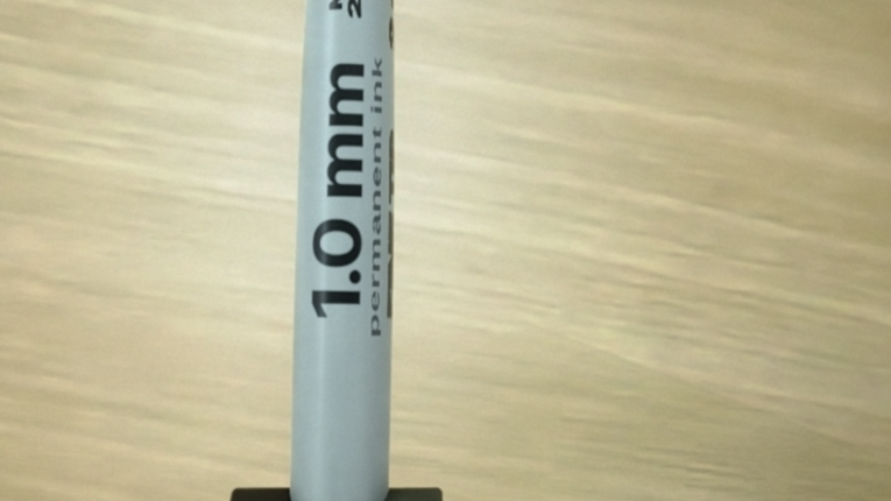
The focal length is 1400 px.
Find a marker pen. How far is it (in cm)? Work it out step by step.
Pixel: (351, 213)
Endpoints: (298, 142), (394, 144)
Span in the image = √((394 - 298)² + (144 - 142)²) = 96 px
Physical span ≈ 1.1 cm
Depth = focal length × physical span / span in the image = 1400 × 1.1 / 96 = 16.0 cm
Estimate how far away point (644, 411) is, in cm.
31.8
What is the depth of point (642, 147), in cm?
29.1
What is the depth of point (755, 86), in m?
0.286
